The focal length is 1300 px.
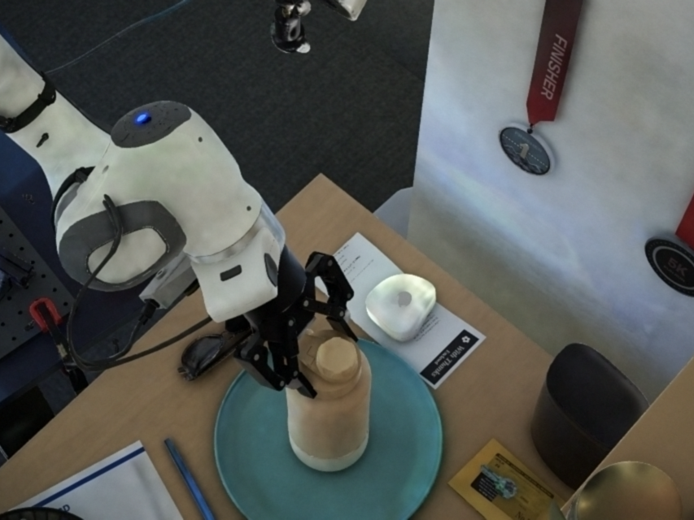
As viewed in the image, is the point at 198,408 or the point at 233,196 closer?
the point at 233,196

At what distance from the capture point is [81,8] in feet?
9.149

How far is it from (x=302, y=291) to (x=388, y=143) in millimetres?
1419

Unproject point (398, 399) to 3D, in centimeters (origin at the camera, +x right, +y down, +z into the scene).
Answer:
(6.1, 16.7, 156.0)

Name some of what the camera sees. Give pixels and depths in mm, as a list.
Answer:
- sunglasses (206, 343): 1579 mm
- white rounded case (398, 301): 1600 mm
- cream water bottle (320, 424): 1372 mm

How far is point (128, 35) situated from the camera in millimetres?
2757

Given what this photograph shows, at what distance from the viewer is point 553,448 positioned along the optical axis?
1482mm

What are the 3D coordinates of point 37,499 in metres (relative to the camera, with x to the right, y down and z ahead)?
(-0.356, 0.276, 1.501)

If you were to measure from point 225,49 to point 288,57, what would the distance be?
0.133 m

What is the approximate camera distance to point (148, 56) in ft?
8.964

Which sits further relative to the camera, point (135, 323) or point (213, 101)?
point (213, 101)

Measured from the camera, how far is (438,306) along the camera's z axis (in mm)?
1622

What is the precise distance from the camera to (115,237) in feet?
3.649

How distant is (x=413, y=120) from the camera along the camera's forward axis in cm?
266.4

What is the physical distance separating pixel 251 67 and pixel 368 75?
0.246 m

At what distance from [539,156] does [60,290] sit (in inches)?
24.65

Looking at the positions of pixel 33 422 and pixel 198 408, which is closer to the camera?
pixel 198 408

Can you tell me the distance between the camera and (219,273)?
1180 mm
